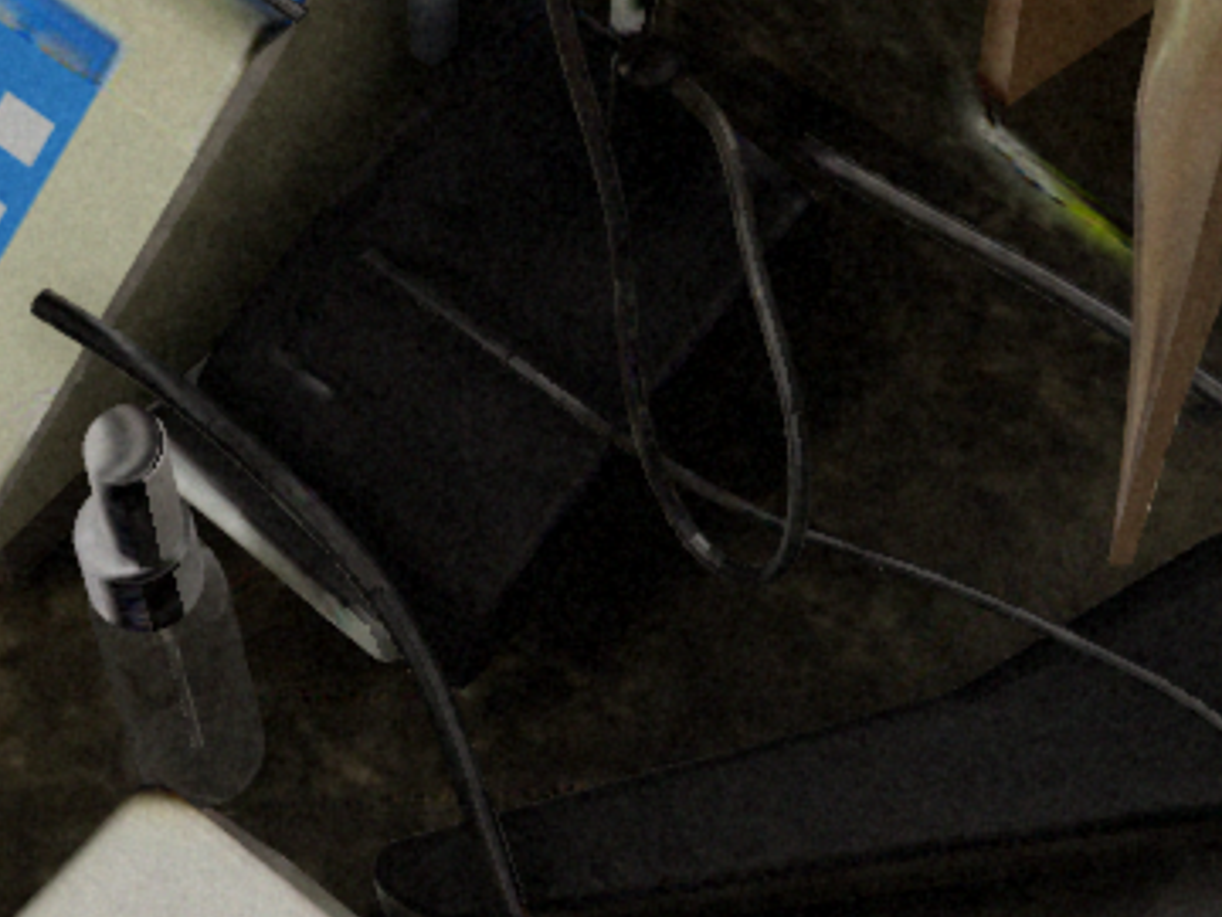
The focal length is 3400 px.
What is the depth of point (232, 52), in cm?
64.5
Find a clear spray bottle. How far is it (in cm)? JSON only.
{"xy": [201, 728], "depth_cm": 62.8}
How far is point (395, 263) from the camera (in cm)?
65.2
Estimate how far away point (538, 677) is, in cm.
66.9
